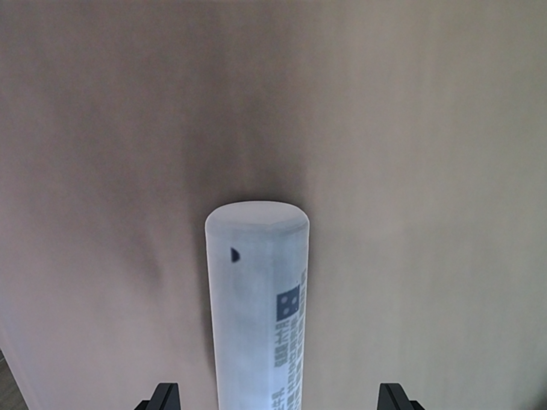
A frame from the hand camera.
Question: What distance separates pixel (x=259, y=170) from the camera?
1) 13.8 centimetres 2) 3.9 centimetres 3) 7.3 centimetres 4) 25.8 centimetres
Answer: 1

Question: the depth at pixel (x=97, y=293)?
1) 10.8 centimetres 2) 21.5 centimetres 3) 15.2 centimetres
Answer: 3

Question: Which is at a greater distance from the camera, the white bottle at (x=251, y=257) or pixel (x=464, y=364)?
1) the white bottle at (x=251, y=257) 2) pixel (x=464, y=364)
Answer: 2

